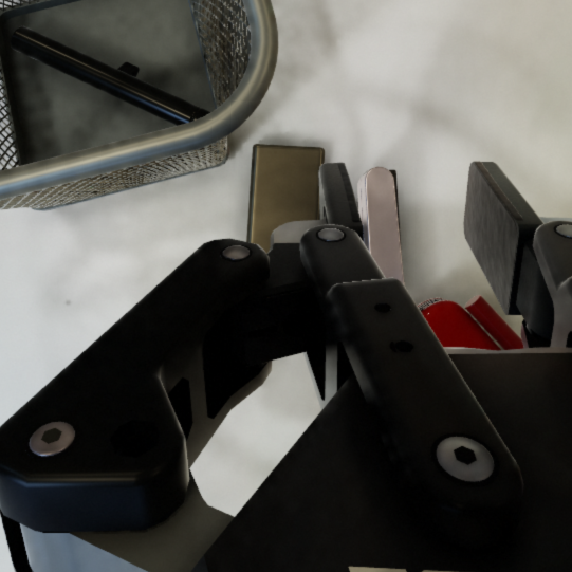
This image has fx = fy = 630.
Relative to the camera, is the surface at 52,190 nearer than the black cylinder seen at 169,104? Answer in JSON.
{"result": true}

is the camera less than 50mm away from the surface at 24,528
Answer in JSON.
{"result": false}

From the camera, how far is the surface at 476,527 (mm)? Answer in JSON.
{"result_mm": 69}

